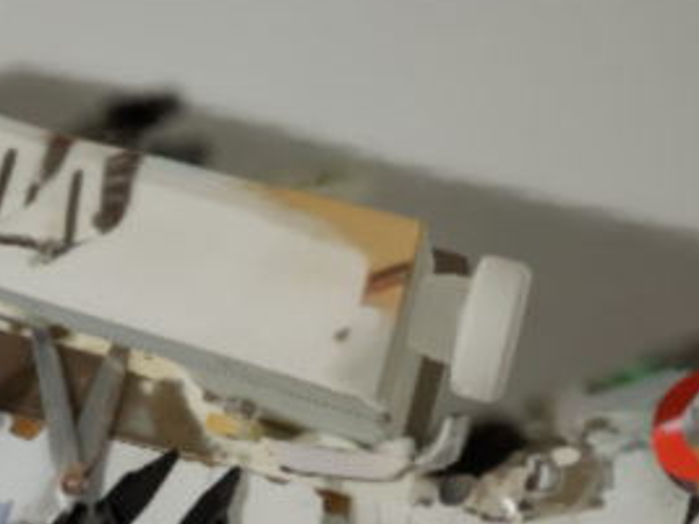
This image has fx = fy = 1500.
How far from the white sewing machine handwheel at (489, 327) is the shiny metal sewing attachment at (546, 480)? 0.179 m.
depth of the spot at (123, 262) 0.780 m.
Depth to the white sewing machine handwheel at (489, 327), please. 0.773 m.
